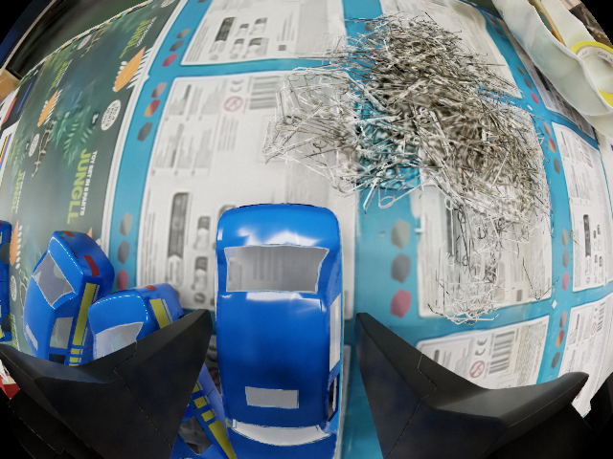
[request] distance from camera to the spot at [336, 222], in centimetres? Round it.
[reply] 8 centimetres
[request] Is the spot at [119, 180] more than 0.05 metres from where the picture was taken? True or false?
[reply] True
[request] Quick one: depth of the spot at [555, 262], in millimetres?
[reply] 104 millimetres
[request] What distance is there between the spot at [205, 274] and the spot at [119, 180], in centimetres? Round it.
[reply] 8 centimetres
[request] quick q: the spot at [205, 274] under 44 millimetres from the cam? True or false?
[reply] False
